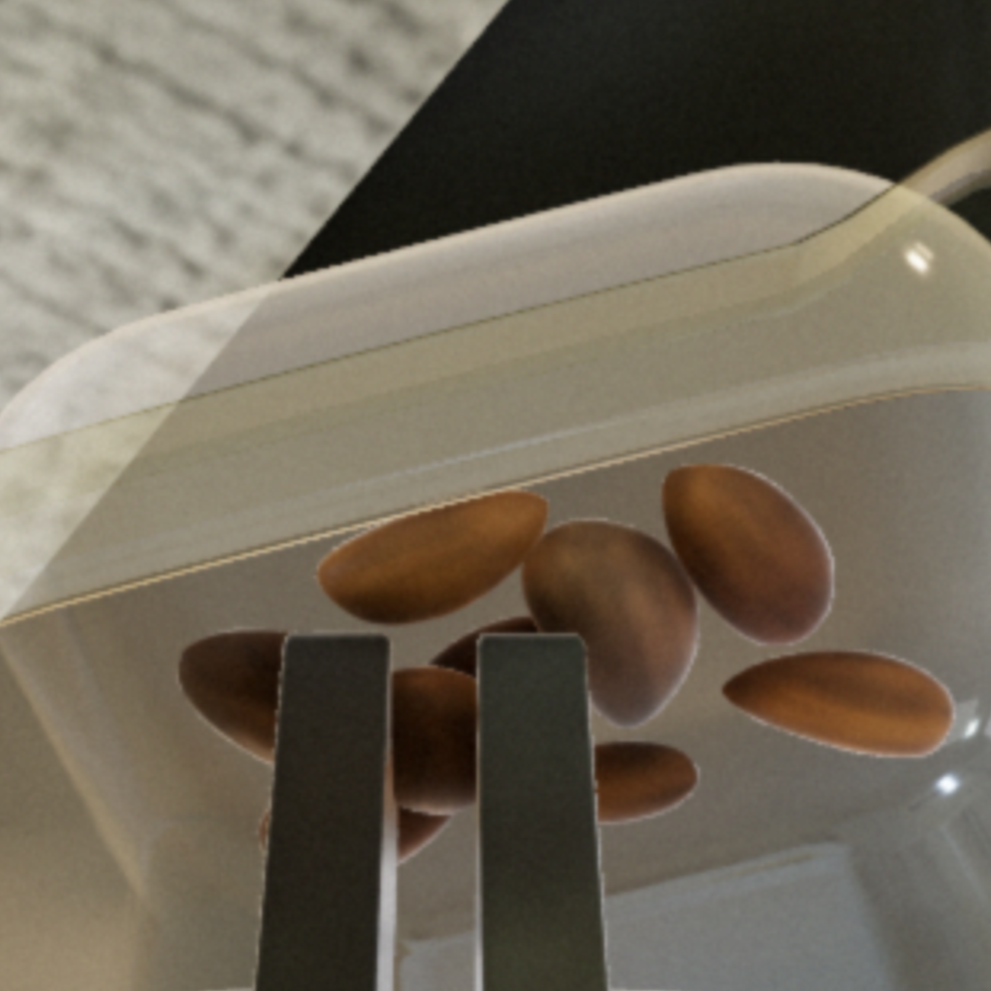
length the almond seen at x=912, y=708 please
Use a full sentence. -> Along its longest axis, the almond seen at x=912, y=708 measures 1.7 cm.
